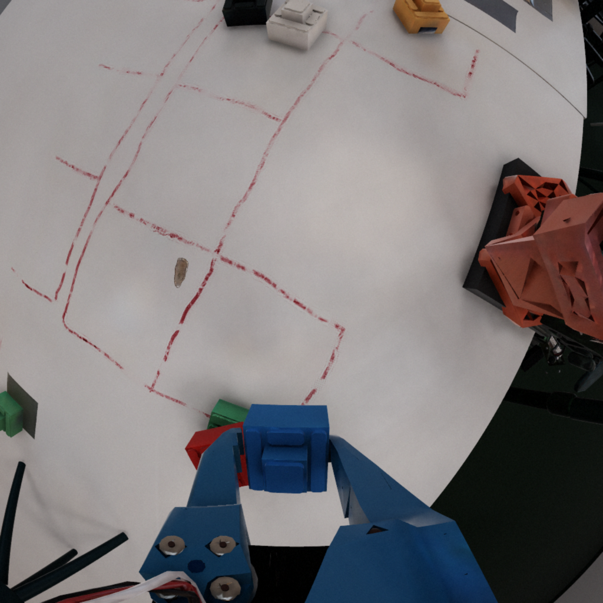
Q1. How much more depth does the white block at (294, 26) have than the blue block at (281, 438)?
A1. 1.6 inches

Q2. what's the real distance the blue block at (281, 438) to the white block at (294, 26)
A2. 9.2 inches

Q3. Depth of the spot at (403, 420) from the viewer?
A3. 7.6 inches

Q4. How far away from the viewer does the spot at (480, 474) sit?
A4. 40.1 inches

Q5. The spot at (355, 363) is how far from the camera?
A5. 7.4 inches

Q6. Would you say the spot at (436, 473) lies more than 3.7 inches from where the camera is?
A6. yes

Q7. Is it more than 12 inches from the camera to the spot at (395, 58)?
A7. no

